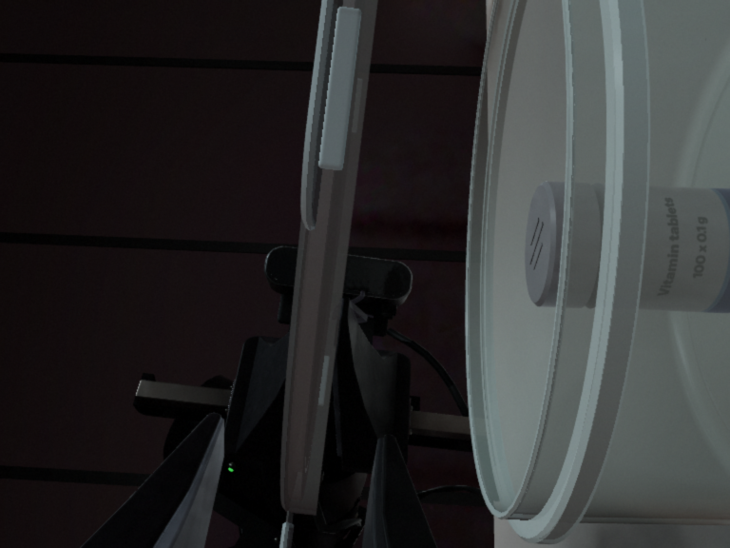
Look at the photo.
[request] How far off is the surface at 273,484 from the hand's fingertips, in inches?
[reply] 9.3
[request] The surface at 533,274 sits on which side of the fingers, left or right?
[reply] right
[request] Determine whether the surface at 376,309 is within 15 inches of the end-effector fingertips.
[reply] yes
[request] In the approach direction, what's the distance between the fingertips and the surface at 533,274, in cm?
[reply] 7.2
